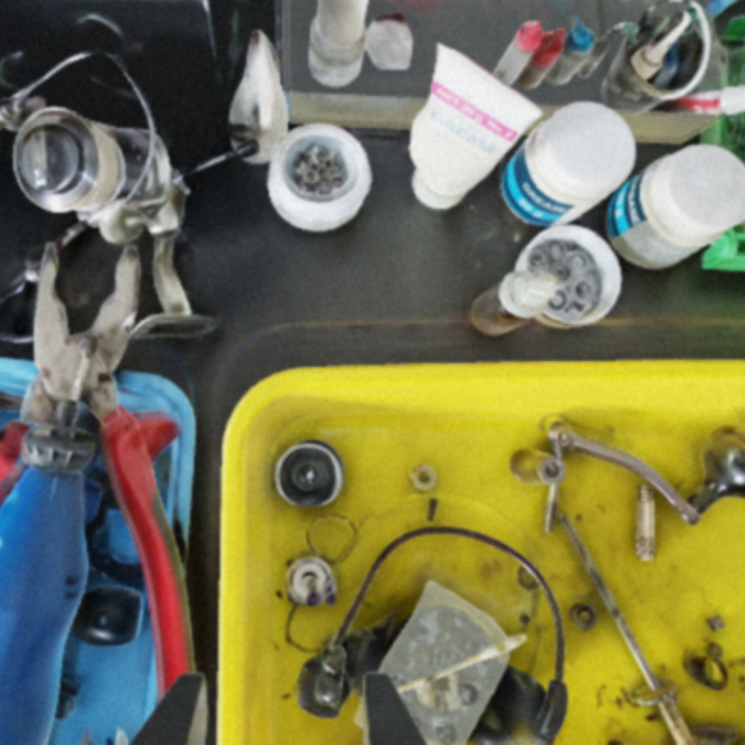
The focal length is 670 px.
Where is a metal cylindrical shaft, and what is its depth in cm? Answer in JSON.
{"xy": [644, 503], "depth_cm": 31.1}
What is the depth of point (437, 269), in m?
0.338
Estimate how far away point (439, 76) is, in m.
0.285
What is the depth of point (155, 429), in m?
0.270
